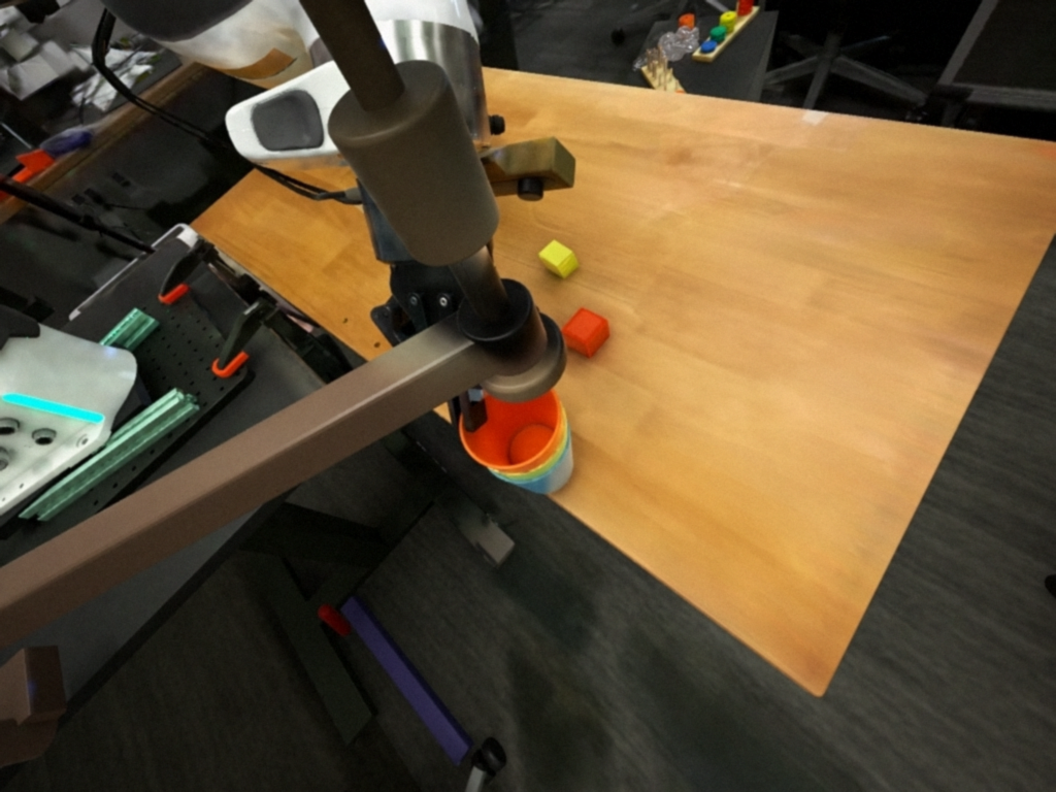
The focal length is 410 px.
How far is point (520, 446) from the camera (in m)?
0.371
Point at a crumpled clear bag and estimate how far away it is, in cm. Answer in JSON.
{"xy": [669, 46], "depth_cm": 104.2}
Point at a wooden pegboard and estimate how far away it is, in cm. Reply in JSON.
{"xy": [660, 77], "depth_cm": 99.7}
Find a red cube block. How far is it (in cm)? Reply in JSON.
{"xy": [591, 334], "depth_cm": 42.6}
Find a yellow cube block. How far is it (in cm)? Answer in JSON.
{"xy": [558, 261], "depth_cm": 48.5}
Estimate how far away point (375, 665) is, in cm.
107.0
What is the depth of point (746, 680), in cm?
86.4
